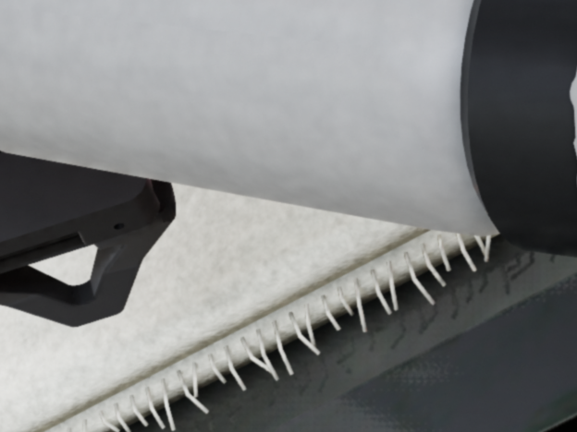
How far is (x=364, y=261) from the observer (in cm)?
103.5

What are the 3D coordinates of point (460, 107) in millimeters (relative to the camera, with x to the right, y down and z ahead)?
(29, -18, 654)

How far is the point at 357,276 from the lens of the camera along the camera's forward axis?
40.85 inches

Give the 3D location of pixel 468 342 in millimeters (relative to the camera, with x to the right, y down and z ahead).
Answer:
(46, 32, 1000)

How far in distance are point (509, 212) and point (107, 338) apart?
414 millimetres

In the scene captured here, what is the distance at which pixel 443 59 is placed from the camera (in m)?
0.653

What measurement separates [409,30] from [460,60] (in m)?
0.010

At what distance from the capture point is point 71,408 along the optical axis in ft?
3.501

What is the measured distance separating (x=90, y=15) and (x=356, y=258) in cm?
35.1

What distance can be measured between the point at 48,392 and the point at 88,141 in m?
0.371

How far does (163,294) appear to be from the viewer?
105.5cm

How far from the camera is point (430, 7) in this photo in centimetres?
65.4

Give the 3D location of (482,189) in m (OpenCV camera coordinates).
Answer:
(0.033, -0.004, 0.655)

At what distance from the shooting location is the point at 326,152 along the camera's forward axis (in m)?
0.670

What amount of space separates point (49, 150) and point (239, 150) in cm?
4.7

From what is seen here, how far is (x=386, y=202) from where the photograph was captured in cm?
67.3

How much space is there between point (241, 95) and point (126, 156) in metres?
0.035

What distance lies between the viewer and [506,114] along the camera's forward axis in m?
0.645
